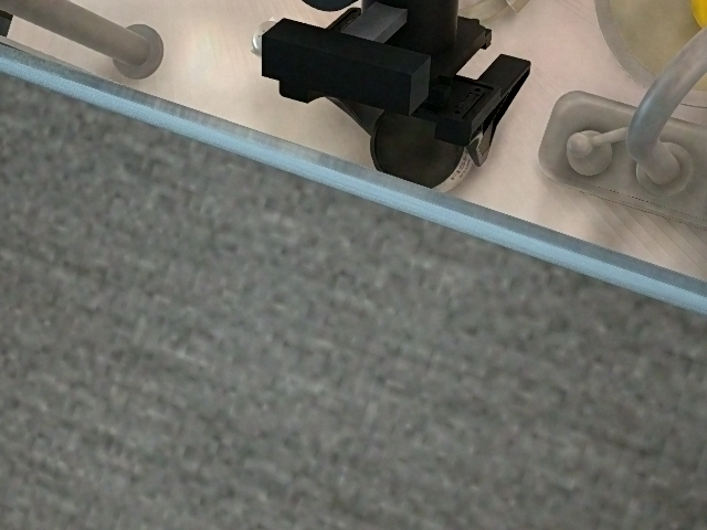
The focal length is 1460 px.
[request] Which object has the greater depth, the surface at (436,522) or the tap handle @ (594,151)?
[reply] surface at (436,522)
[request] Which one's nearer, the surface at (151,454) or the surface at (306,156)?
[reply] surface at (306,156)
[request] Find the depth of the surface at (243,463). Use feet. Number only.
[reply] 5.0
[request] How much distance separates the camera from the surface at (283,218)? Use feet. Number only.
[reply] 5.1
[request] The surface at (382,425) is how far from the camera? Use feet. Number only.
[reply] 4.9
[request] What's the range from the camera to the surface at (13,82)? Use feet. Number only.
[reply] 5.5
